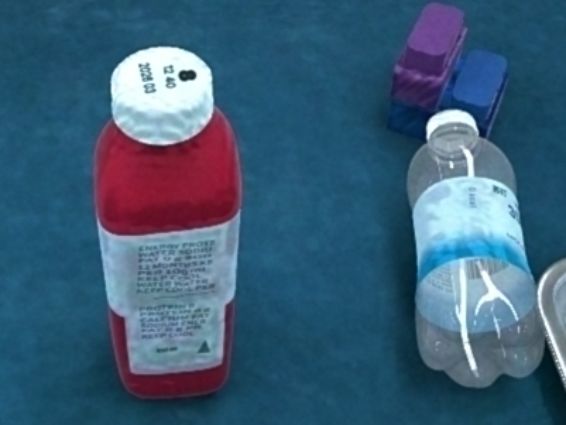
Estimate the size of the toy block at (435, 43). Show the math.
True size ≈ 7.1 cm
Opposite edges: (408, 102), (453, 7)
Size in the image = √((453 - 408)² + (102 - 7)²) = 105 px
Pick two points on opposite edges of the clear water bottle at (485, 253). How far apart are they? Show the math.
True size ≈ 5.3 cm
Opposite edges: (417, 259), (524, 251)
Size in the image = √((524 - 417)² + (259 - 251)²) = 107 px
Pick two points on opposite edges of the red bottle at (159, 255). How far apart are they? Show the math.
True size ≈ 5.8 cm
Opposite edges: (103, 262), (236, 246)
Size in the image = √((236 - 103)² + (262 - 246)²) = 134 px
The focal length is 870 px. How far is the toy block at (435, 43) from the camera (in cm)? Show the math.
Depth = focal length · true size / size in the image = 870 · 7.1 / 105 = 58.8 cm
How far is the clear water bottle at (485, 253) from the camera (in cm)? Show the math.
Depth = focal length · true size / size in the image = 870 · 5.3 / 107 = 43.1 cm
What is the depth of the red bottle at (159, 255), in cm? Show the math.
Depth = focal length · true size / size in the image = 870 · 5.8 / 134 = 37.7 cm
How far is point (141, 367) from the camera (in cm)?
41.7
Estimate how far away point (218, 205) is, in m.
0.353
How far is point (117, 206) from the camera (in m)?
0.348
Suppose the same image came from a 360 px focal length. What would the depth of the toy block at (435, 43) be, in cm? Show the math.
Depth = focal length · true size / size in the image = 360 · 7.1 / 105 = 24.3 cm
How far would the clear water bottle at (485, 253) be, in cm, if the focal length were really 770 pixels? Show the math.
Depth = focal length · true size / size in the image = 770 · 5.3 / 107 = 38.1 cm
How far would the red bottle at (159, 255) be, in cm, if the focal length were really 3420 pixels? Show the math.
Depth = focal length · true size / size in the image = 3420 · 5.8 / 134 = 148.0 cm
